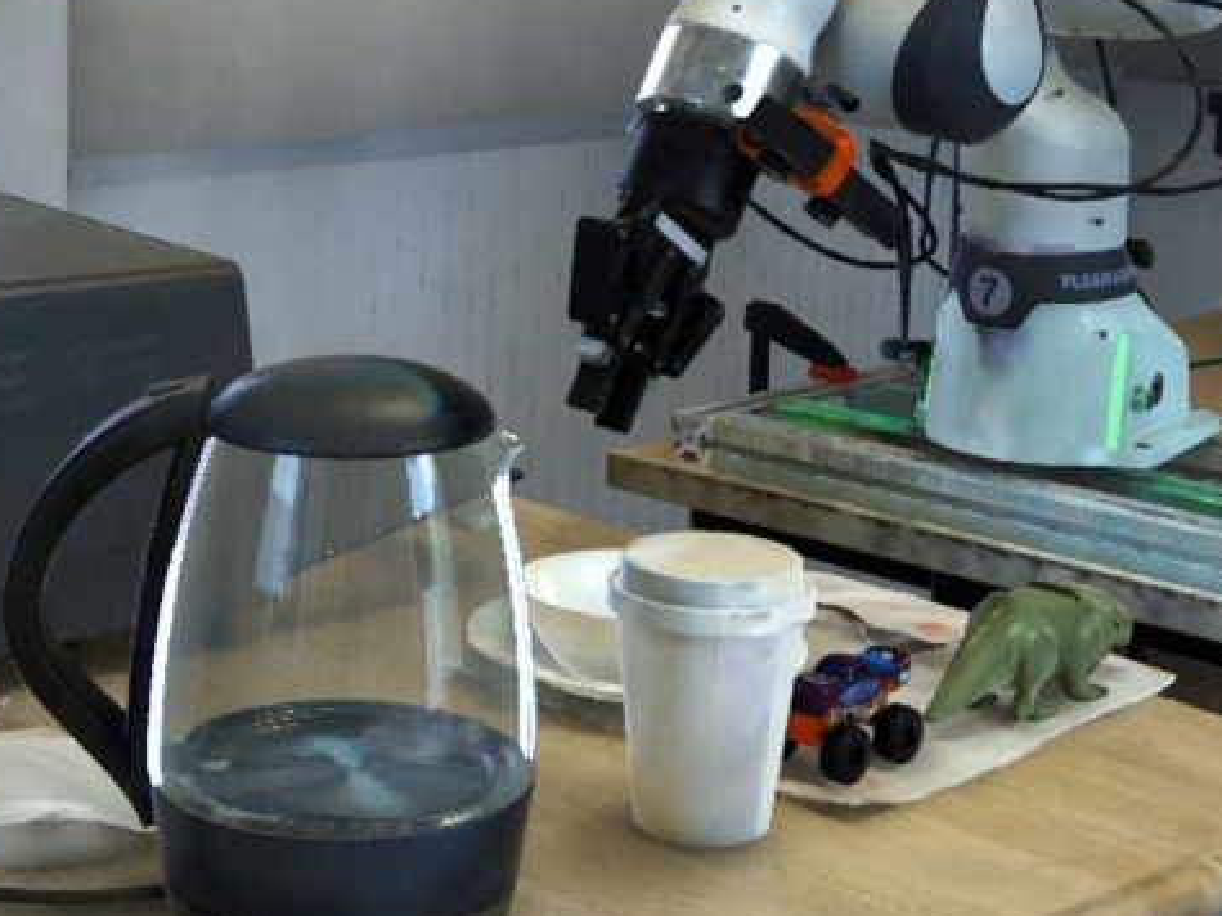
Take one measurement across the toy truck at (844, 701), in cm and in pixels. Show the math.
Physical size ≈ 5.9 cm
Edge pixels: (836, 653), (859, 781)
Size in pixels = √((859 − 836)² + (781 − 653)²) = 130 px
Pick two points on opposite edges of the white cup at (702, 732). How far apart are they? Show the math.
Physical size ≈ 6.8 cm
Edge pixels: (625, 729), (784, 737)
Size in pixels = √((784 − 625)² + (737 − 729)²) = 159 px
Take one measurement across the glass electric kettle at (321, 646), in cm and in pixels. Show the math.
Physical size ≈ 20.6 cm
Edge pixels: (13, 663), (532, 636)
Size in pixels = √((532 − 13)² + (663 − 636)²) = 520 px
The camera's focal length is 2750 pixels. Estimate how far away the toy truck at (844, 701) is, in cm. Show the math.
Distance = focal length × physical size / size in pixels = 2750 × 5.9 / 130 = 124.8 cm
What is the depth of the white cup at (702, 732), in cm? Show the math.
Distance = focal length × physical size / size in pixels = 2750 × 6.8 / 159 = 117.6 cm
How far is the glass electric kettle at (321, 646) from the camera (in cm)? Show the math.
Distance = focal length × physical size / size in pixels = 2750 × 20.6 / 520 = 108.9 cm
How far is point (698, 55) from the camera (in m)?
1.557
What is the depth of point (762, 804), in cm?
118.0
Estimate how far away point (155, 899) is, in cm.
111.2
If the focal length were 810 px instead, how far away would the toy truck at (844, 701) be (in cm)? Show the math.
Distance = focal length × physical size / size in pixels = 810 × 5.9 / 130 = 36.8 cm
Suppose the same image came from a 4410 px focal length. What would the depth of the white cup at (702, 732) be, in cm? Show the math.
Distance = focal length × physical size / size in pixels = 4410 × 6.8 / 159 = 188.6 cm
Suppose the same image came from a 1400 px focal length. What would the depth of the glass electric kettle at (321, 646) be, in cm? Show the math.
Distance = focal length × physical size / size in pixels = 1400 × 20.6 / 520 = 55.5 cm
